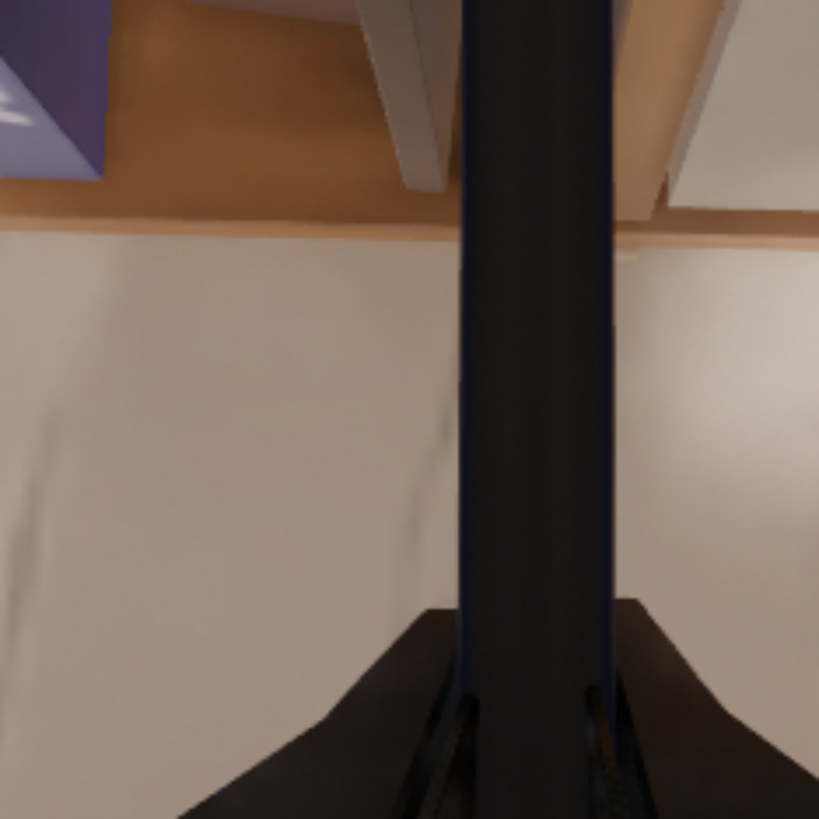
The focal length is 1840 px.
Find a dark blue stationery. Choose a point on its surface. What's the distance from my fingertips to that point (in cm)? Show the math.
Where the fingertips would meet: at (543, 681), depth ≈ 16.8 cm
Dark blue stationery: at (540, 813), depth ≈ 13.6 cm
Ahead = object depth - fingertip depth = 13.6 - 16.8 = -3.2 cm
Right of the fingertips ≈ 0.0 cm
Down from the fingertips ≈ 0.6 cm
Distance = √(ahead² + right² + down²) = √((-3.2)² + 0.0² + 0.6²) = 3.3 cm
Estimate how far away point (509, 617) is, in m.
0.138
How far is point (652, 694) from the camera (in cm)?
13.5
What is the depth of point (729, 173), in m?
0.360
